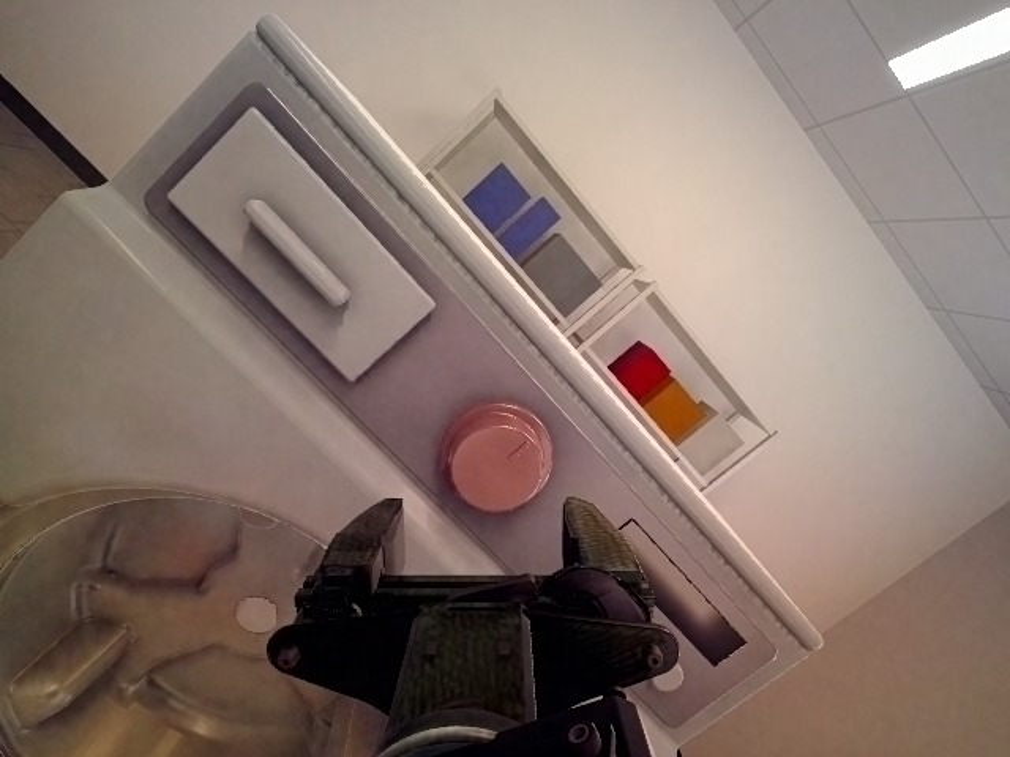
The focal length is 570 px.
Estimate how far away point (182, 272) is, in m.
0.228
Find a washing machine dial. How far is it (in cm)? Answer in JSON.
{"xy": [494, 462], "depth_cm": 23.2}
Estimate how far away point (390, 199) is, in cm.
22.8
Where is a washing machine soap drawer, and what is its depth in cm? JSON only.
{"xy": [295, 232], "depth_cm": 22.3}
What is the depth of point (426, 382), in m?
0.243
